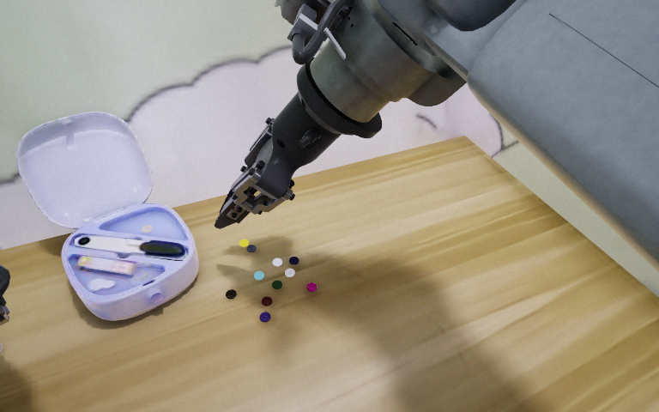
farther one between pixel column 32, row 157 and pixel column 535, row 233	pixel column 535, row 233
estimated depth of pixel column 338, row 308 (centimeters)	42.7
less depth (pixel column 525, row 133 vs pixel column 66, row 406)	pixel column 525, row 133
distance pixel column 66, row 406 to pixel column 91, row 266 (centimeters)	12.4
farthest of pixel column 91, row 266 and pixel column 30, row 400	pixel column 91, row 266
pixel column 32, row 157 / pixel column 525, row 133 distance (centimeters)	45.5
